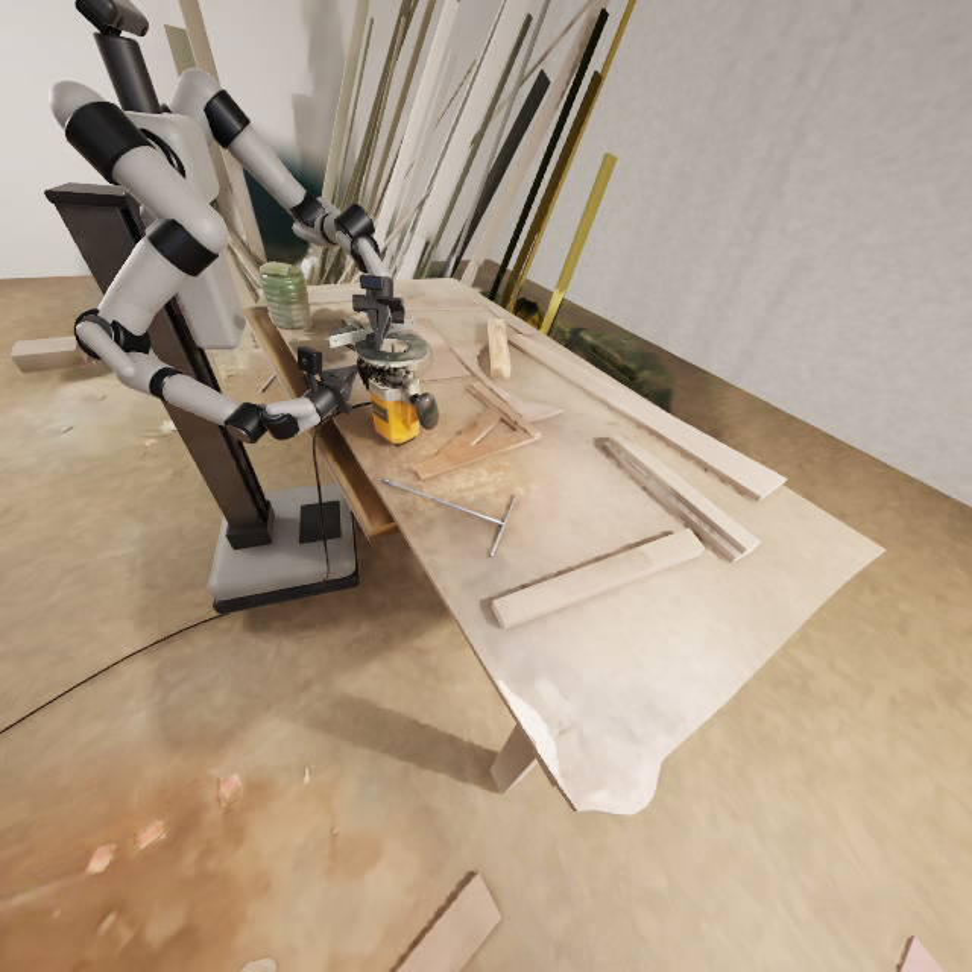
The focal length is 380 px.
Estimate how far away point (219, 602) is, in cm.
131.0
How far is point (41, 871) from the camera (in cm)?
91.0
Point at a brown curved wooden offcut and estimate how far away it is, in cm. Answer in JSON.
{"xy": [450, 365], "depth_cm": 133.6}
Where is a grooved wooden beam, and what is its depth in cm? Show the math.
Position in the image: (706, 524)
Edge pixels: (608, 442), (748, 554)
Size in pixels = √((748 − 608)² + (554 − 442)²) = 179 px
Physical size ≈ 42.6 cm
Distance = focal length × physical size ÷ size in pixels = 380 × 42.6 ÷ 179 = 90.4 cm
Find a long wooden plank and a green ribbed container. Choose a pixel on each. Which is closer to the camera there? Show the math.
Long wooden plank: at (694, 442), depth ≈ 112.8 cm
Green ribbed container: at (278, 293), depth ≈ 131.3 cm
Depths: 112.8 < 131.3
Closer: long wooden plank
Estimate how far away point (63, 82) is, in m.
0.556
